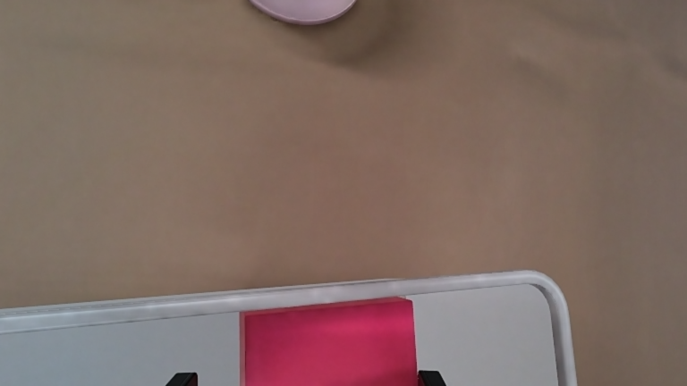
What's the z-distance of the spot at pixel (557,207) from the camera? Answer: 254 millimetres
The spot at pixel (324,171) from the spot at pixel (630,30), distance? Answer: 269 millimetres
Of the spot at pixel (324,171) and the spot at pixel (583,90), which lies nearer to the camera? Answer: the spot at pixel (324,171)
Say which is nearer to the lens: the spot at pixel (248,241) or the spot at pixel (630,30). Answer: the spot at pixel (248,241)
